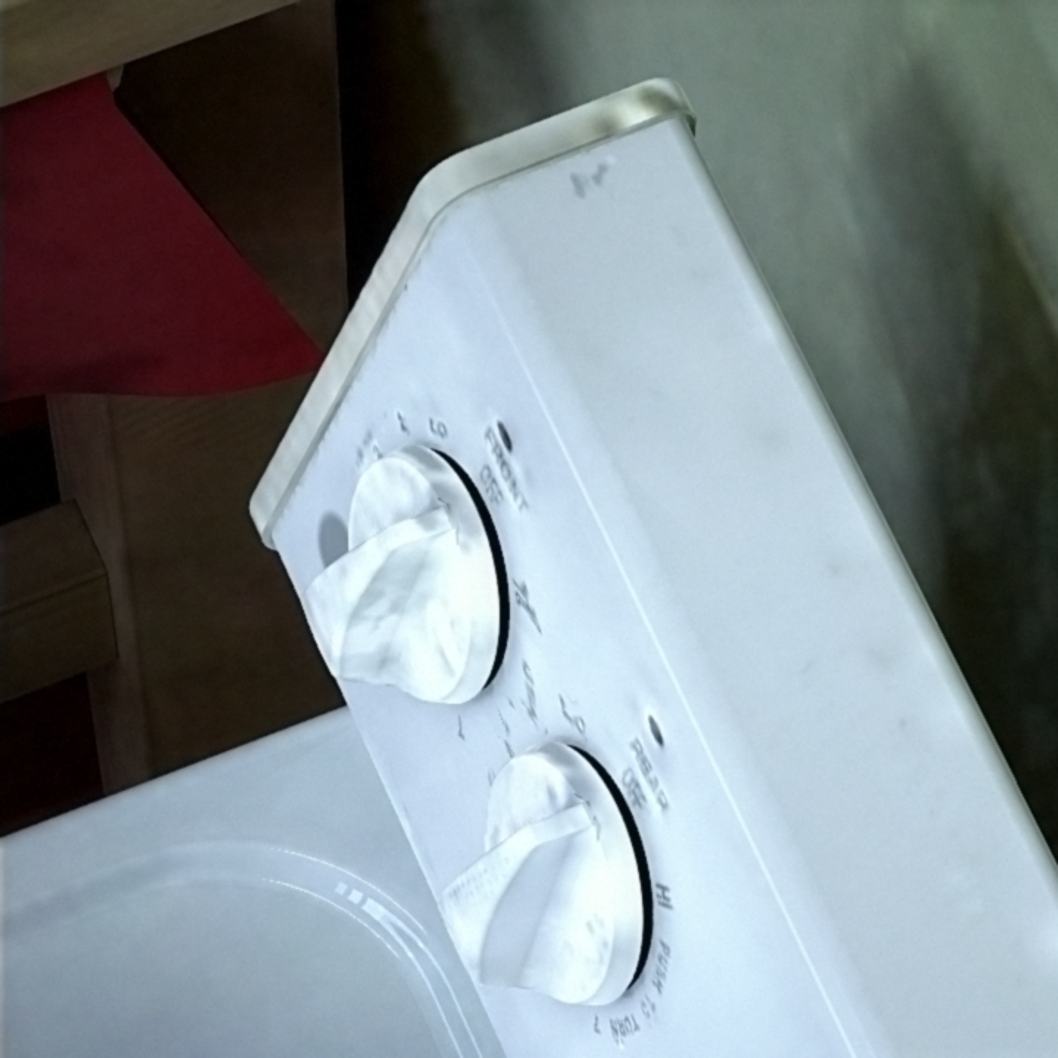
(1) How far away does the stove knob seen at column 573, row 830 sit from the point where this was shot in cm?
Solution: Approximately 115.7 centimeters.
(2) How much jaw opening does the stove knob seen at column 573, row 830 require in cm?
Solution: It's about 3.4 centimeters across.
